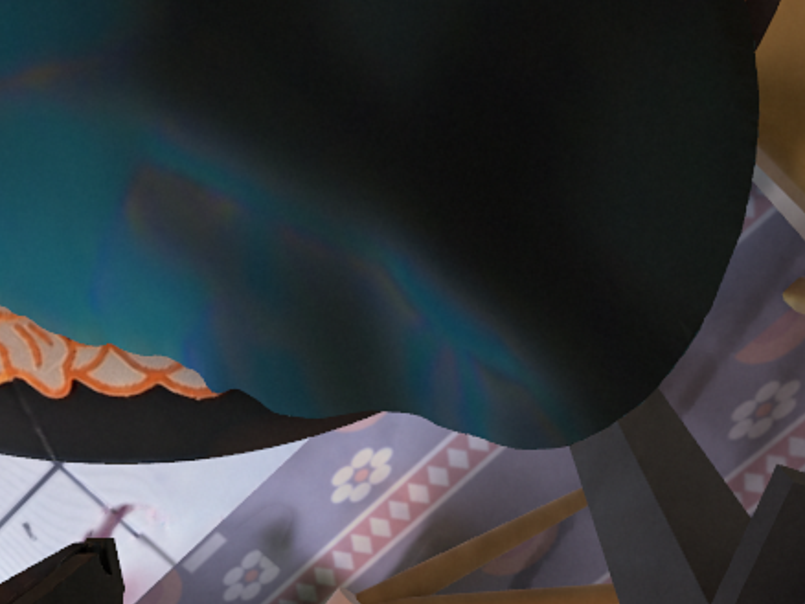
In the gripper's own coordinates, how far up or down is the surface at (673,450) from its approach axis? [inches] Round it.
Down 8 inches.
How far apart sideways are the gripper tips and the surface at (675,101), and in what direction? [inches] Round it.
Right 2 inches.
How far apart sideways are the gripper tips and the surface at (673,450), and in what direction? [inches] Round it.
Right 5 inches.
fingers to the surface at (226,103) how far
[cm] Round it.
15 centimeters.
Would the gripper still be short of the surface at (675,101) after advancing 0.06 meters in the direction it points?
Yes.
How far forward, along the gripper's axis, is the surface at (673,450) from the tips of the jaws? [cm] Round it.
30 centimeters.
